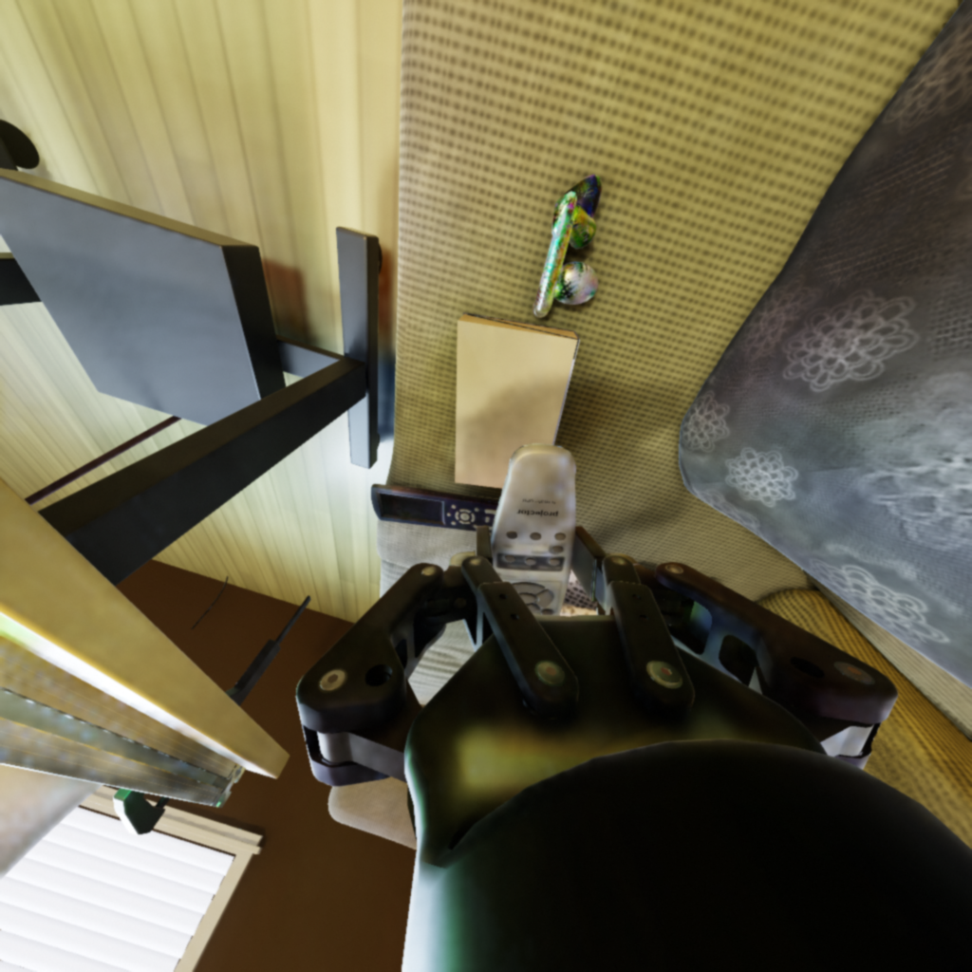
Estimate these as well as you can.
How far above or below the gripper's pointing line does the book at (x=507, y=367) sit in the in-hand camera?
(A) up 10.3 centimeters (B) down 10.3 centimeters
(A) up 10.3 centimeters
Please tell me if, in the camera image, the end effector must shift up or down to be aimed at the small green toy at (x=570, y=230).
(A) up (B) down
(A) up
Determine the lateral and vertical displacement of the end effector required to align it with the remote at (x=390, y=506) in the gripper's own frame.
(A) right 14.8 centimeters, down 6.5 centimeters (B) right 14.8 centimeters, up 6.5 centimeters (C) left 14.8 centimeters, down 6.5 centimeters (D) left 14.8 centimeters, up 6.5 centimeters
(C) left 14.8 centimeters, down 6.5 centimeters
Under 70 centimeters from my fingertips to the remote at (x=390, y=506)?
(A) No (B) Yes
(B) Yes
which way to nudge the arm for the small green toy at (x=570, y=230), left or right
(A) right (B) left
(A) right
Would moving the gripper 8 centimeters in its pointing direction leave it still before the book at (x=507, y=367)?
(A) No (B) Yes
(B) Yes
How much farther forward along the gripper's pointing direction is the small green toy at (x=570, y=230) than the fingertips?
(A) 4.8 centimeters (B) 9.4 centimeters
(B) 9.4 centimeters
